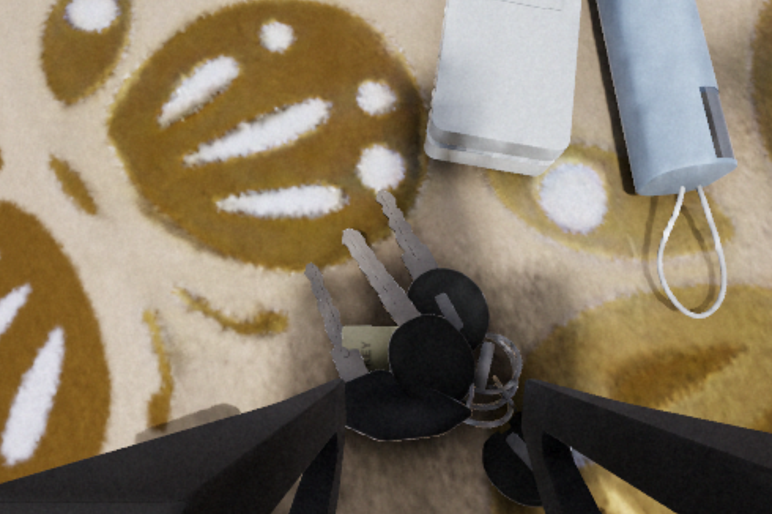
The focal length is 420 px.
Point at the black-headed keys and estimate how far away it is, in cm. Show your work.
Position in the image: (419, 355)
Endpoints: (363, 362), (416, 309)
Size in pixels = √((416 - 363)² + (362 - 309)²) = 75 px
Actual size ≈ 2.5 cm
Depth = focal length × actual size / size in pixels = 420 × 2.5 / 75 = 14.0 cm
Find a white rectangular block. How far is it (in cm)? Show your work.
Position in the image: (512, 81)
Endpoints: (438, 53), (574, 74)
Size in pixels = √((574 - 438)² + (74 - 53)²) = 138 px
Actual size ≈ 4.9 cm
Depth = focal length × actual size / size in pixels = 420 × 4.9 / 138 = 14.9 cm
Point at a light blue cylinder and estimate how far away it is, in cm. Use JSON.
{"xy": [638, 21], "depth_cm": 15.3}
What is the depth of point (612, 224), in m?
0.162
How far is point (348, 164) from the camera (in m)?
0.161
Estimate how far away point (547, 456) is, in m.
0.093
